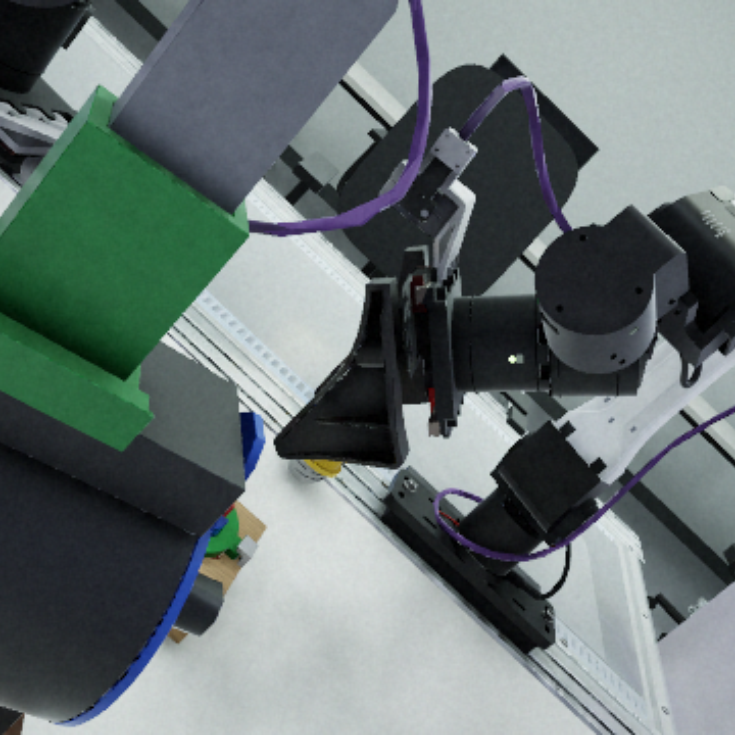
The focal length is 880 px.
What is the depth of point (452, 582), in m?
0.781
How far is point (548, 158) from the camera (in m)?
2.236
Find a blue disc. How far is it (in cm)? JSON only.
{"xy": [190, 617], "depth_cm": 31.0}
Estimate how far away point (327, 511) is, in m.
0.716
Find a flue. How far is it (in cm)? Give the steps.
Position in the image: (211, 60)
Edge pixels: (183, 9), (314, 113)
Span in pixels = √((314 - 183)² + (113 - 9)²) = 167 px
Real span ≈ 4.0 cm
Distance = focal length · real span / span in pixels = 880 · 4.0 / 167 = 21.1 cm
